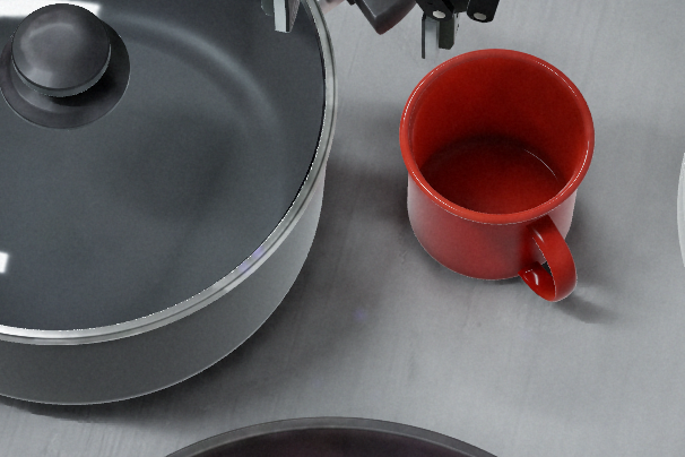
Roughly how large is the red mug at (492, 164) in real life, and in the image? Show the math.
Physical size ~ 11.2 cm
Edge pixels: (478, 279), (508, 49)
Size in pixels = sqrt((508 - 478)**2 + (279 - 49)**2) = 232 px
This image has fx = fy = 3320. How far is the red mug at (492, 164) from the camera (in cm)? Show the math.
Depth = focal length * physical size / size in pixels = 3320 * 11.2 / 232 = 160.3 cm
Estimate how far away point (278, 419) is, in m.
1.57
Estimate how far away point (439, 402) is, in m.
1.57
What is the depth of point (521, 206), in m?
1.62
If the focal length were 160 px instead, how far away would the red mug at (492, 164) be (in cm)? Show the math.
Depth = focal length * physical size / size in pixels = 160 * 11.2 / 232 = 7.7 cm
